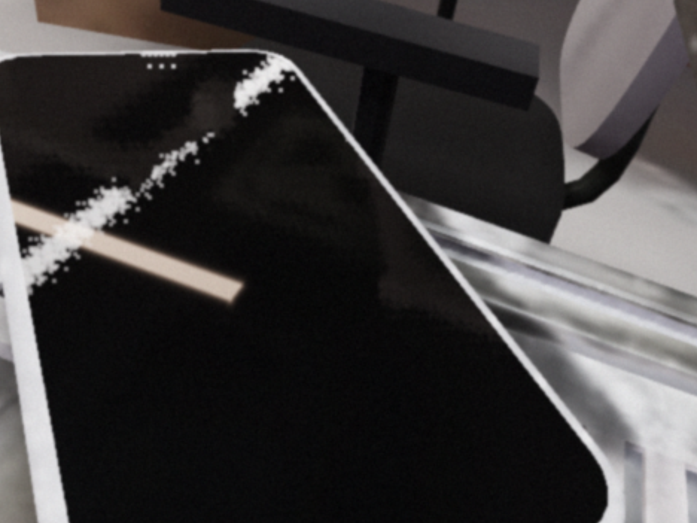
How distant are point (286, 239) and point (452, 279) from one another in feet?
0.105

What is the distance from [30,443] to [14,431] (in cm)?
2.0

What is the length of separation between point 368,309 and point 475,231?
0.162ft

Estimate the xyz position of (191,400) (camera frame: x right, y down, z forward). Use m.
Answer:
(-0.021, 0.019, 0.096)

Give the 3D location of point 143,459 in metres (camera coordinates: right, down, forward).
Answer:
(-0.025, 0.025, 0.088)

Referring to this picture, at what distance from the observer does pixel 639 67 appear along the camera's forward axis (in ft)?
1.588

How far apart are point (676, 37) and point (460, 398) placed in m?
0.469

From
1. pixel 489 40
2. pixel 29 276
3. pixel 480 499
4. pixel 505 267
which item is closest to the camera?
pixel 480 499

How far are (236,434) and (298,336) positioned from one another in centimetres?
2.0

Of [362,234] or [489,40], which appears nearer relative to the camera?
[362,234]

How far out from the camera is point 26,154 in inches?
5.21

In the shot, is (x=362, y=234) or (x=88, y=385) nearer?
(x=88, y=385)

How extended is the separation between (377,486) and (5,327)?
0.069 m

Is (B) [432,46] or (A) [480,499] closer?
(A) [480,499]

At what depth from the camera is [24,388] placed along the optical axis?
95 millimetres

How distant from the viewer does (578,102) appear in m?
0.639

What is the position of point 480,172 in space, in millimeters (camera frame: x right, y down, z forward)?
(158, -105, 734)

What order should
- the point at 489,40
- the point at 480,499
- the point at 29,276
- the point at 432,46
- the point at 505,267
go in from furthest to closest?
the point at 489,40, the point at 432,46, the point at 505,267, the point at 29,276, the point at 480,499

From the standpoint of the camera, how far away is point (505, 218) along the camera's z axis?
66.6 cm

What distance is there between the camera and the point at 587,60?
2.199 feet

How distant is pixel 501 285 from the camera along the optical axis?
13.7 cm

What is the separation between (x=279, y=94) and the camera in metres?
0.165

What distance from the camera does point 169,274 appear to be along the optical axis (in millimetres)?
113
